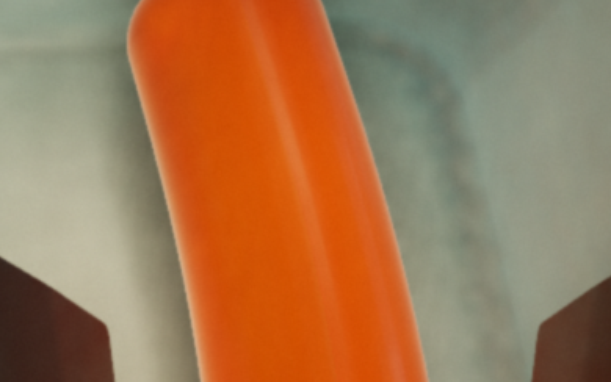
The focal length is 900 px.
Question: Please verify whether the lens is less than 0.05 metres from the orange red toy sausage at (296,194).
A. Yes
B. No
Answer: B.

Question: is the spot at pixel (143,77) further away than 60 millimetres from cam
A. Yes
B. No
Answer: A.

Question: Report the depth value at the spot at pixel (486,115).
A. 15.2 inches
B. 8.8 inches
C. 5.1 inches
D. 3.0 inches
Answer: C.

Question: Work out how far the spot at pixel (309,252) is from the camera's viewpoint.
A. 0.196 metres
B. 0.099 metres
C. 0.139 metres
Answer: B.

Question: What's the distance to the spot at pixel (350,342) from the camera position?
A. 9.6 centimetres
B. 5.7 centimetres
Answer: A.

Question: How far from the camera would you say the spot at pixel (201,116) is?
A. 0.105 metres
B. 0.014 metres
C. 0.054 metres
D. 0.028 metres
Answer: A.

